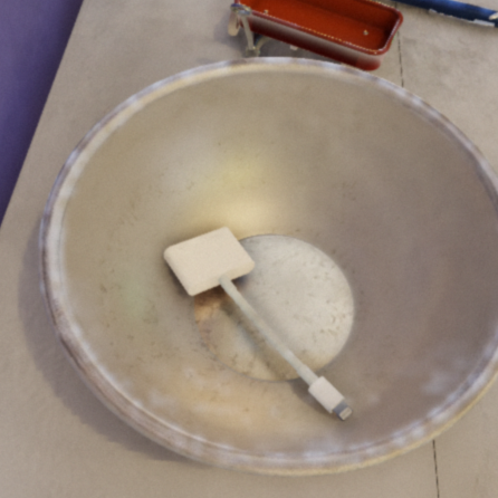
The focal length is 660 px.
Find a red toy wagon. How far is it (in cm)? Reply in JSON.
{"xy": [353, 26], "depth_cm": 42.8}
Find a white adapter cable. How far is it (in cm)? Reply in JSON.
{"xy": [198, 258], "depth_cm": 32.4}
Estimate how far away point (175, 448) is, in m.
0.214
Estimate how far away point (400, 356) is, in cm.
30.3
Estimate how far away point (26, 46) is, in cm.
40.7
